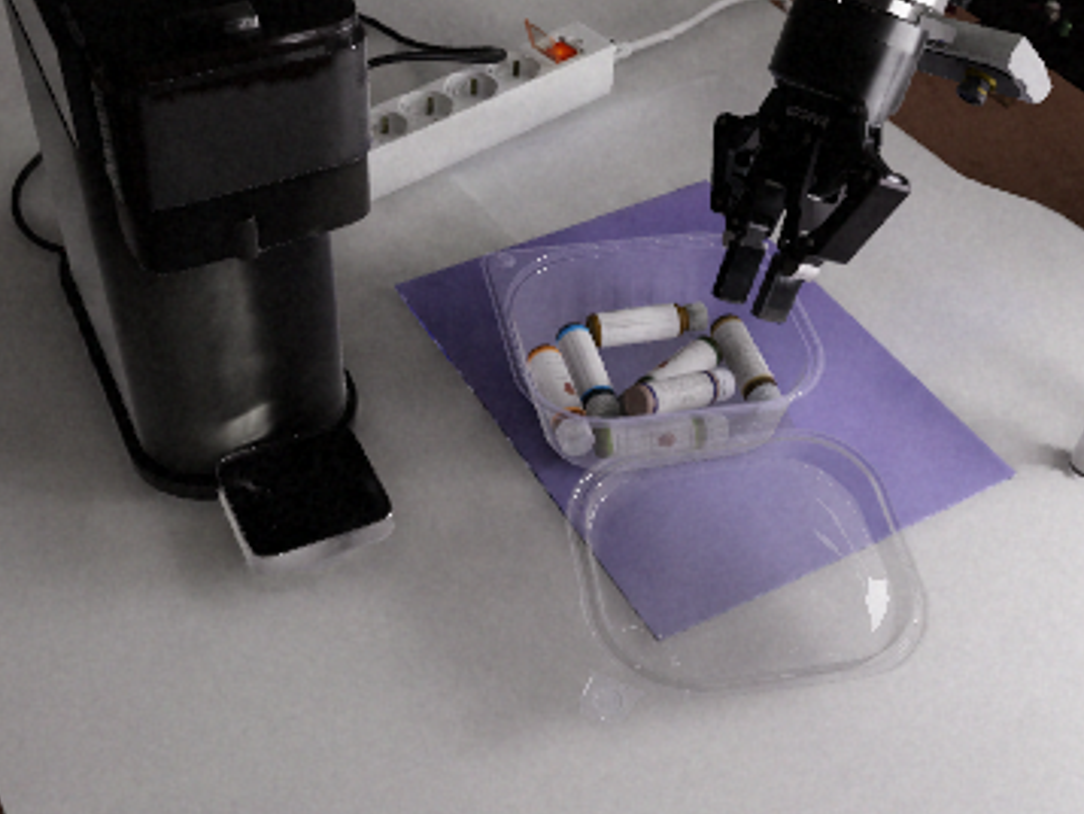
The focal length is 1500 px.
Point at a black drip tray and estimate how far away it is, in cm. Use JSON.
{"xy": [286, 454], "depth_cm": 85.7}
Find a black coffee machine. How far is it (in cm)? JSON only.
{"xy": [226, 31], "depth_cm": 66.3}
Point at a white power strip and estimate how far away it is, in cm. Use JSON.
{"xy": [463, 110], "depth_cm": 109.5}
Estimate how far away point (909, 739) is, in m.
0.773
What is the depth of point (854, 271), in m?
1.041
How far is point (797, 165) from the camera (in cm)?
81.3
